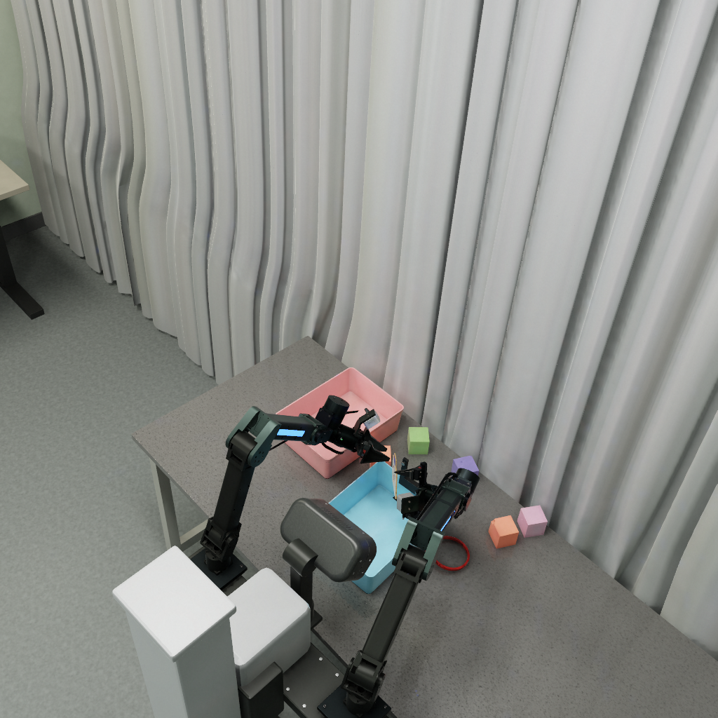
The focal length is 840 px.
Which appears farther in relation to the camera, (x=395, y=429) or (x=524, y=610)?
(x=395, y=429)

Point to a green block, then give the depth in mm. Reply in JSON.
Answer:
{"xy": [416, 443], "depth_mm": 2603}

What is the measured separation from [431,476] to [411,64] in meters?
1.197

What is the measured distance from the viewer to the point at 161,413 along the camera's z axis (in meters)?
3.739

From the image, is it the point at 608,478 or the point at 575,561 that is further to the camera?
the point at 575,561

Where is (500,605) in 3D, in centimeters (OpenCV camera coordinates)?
(37.9, 66.2, 226.7)

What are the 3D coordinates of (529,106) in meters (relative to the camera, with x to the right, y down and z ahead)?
(0.371, -0.550, 1.835)

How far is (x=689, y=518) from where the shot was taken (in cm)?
205.8

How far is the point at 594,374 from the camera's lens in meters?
2.069

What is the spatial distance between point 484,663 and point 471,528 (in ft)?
1.356

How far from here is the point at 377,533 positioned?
2411 mm

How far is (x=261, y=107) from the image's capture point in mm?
2639

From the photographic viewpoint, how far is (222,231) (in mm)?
3152

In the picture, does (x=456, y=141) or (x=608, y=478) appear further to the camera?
(x=608, y=478)

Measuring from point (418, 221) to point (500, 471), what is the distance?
0.788 meters

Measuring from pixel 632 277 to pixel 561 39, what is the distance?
0.538 m

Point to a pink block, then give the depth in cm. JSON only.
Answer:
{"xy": [533, 520], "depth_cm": 239.9}

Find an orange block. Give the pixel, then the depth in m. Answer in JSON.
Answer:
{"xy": [505, 533], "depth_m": 2.364}

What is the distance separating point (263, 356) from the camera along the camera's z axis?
3.375 meters

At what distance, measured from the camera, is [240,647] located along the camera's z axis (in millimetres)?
1803
